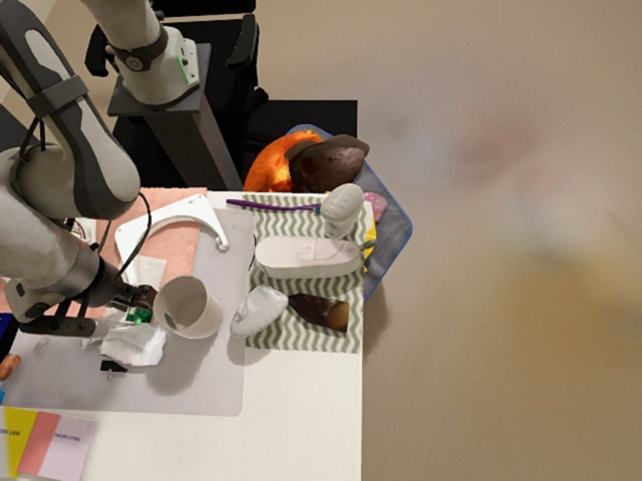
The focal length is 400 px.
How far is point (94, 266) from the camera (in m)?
0.571
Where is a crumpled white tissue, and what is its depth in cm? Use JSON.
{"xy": [145, 336], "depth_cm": 71.8}
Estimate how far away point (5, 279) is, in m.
0.741
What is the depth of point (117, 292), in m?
0.627
